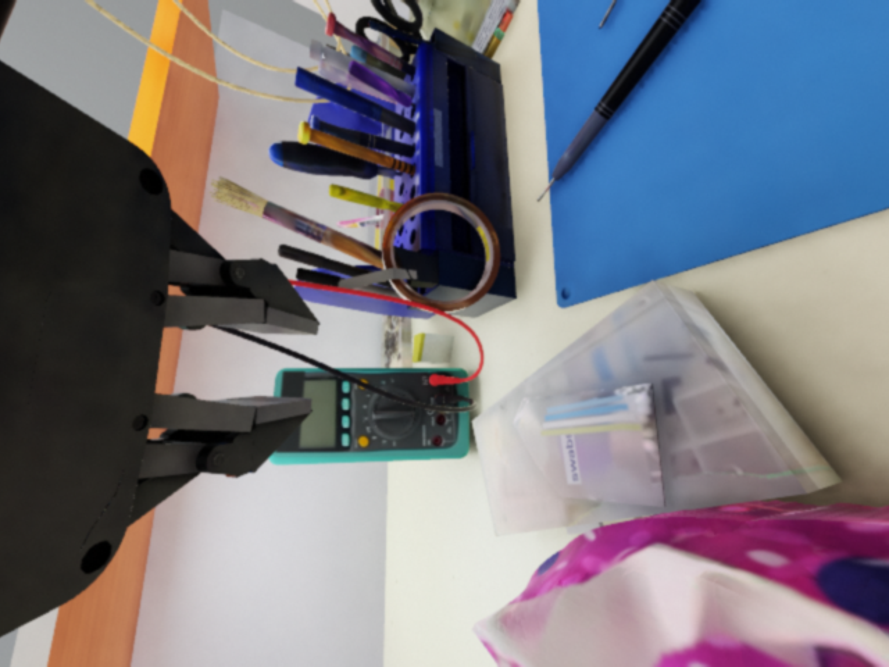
1. Side offset from my fingertips to the black precision screwdriver at [625, 78], in cm?
right 17.3
2. camera view, up or down, to get the fingers pointed at the translucent parts box at [657, 336]
up
3. would 20 centimeters of forward travel leave the gripper short of the small purple screwdriver at [399, 97]
Reply YES or NO.
NO
4. How much should the claw move across and up or down to aim at the small purple screwdriver at [399, 97], in cm?
right 1.8 and up 22.5
5. can u tell if the translucent parts box at [657, 336] is left or right of gripper
right
6. To grab the brown tape roll at [424, 202], do I steer left or right?
right
7. Which is closer to the gripper's jaws: the orange-brown precision screwdriver at [309, 134], or the spot at pixel [570, 218]?
orange-brown precision screwdriver at [309, 134]
8. Please state the horizontal and vertical adjustment that aligns the gripper's axis with the spot at pixel [475, 168]. [cm]
right 8.0 and up 17.2
